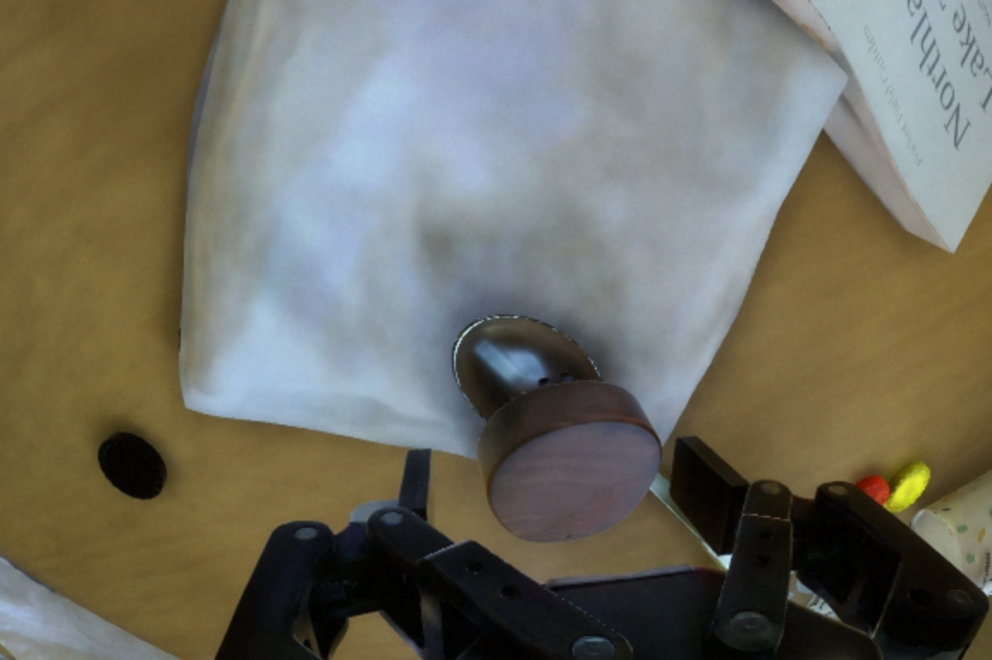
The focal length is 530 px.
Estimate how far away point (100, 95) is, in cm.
11.6
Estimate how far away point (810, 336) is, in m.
0.17
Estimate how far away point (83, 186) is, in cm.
12.9
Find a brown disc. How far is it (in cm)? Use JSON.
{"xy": [549, 476], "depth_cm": 15.1}
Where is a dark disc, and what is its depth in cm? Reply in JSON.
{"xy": [129, 452], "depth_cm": 17.5}
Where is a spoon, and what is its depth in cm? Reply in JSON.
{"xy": [489, 372], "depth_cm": 15.7}
